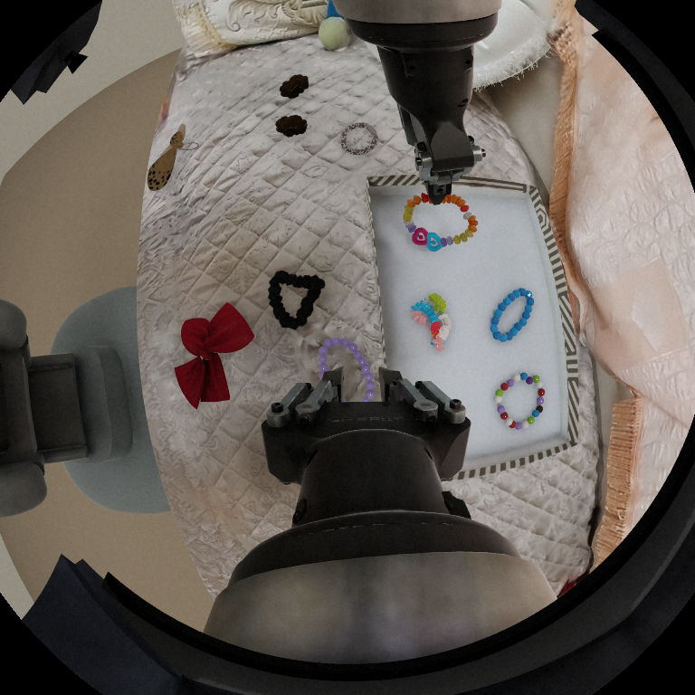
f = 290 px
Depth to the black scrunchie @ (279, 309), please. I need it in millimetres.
305 mm
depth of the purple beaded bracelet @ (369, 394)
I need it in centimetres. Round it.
30 cm
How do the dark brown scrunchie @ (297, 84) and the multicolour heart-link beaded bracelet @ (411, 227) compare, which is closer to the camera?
the multicolour heart-link beaded bracelet
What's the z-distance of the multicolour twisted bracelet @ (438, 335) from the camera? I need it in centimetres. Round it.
30 cm
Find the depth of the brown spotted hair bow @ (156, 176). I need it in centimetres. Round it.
33 cm
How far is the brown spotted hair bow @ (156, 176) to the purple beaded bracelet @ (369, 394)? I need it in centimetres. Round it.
45 cm
